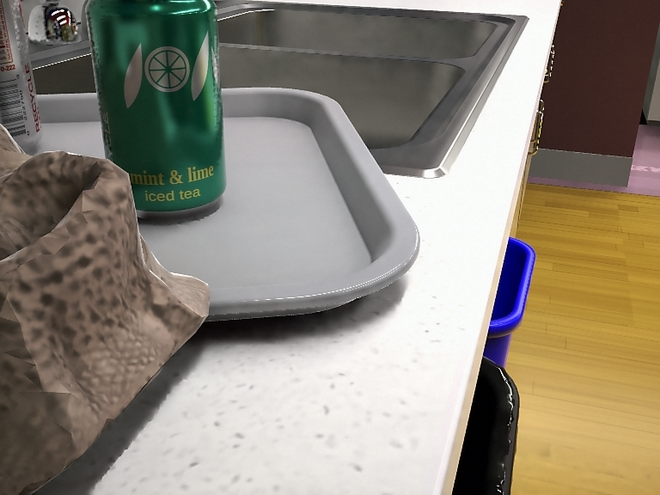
[request] Give me the depth of the point at (x=381, y=144).
(A) 1.687 m
(B) 0.841 m
[reply] B
[request] Which object has the greater depth, the point at (x=498, y=132) or the point at (x=72, y=360)?
(A) the point at (x=72, y=360)
(B) the point at (x=498, y=132)
[reply] B
[request] From the camera, how far is the point at (x=131, y=50)?
(A) 0.301 m
(B) 0.121 m
(C) 0.191 m
(D) 0.474 m
[reply] A
